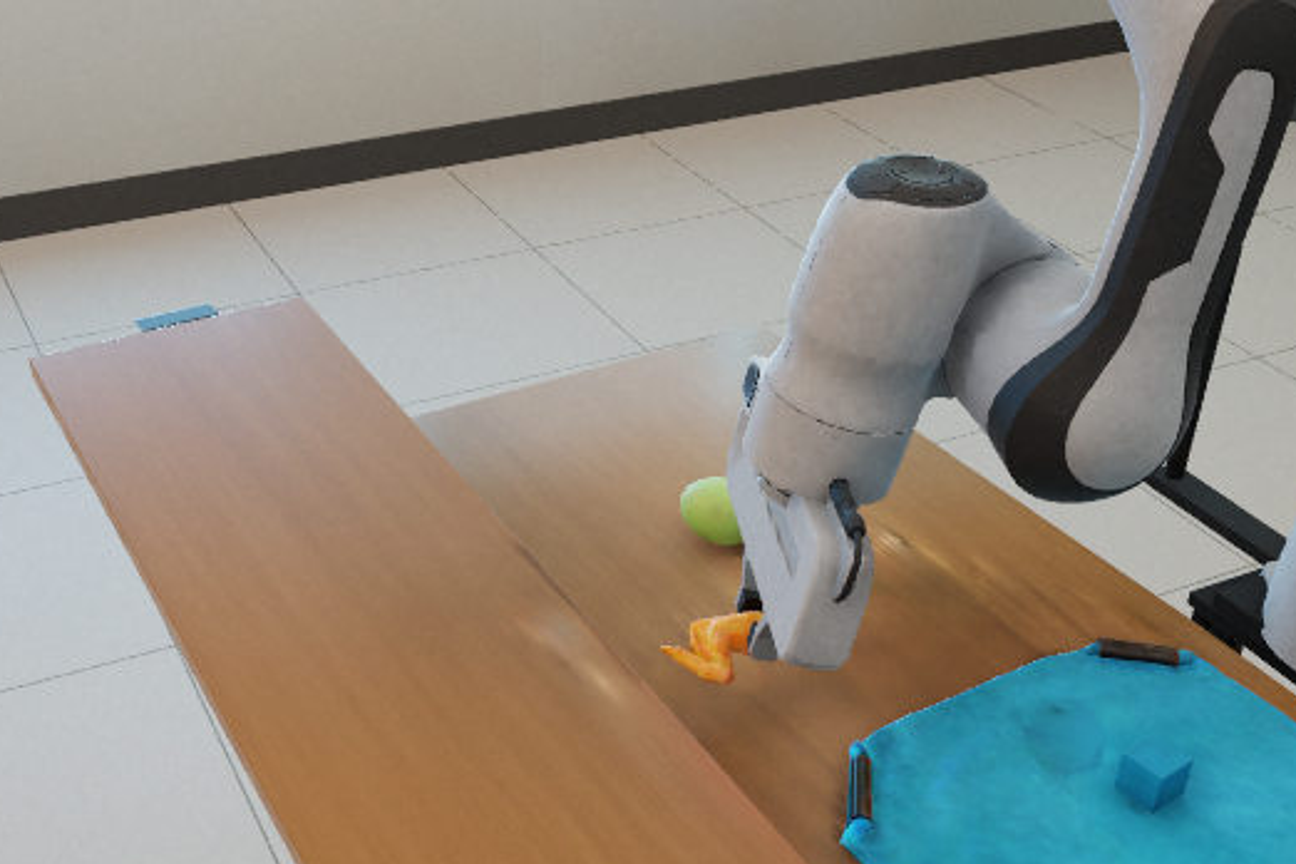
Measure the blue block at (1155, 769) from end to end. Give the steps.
Physical size: about 3.9 cm
Endpoints: (1134, 800), (1172, 745)
Size in pixels = sqrt((1172 - 1134)^2 + (800 - 745)^2) = 67 px
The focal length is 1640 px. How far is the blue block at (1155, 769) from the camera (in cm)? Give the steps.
Distance from the camera = focal length * physical size / size in pixels = 1640 * 3.9 / 67 = 95.5 cm
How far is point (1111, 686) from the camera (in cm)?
103.8
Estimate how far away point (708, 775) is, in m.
0.785
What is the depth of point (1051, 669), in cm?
105.0
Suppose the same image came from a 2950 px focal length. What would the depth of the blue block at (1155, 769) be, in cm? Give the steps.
Distance from the camera = focal length * physical size / size in pixels = 2950 * 3.9 / 67 = 171.7 cm
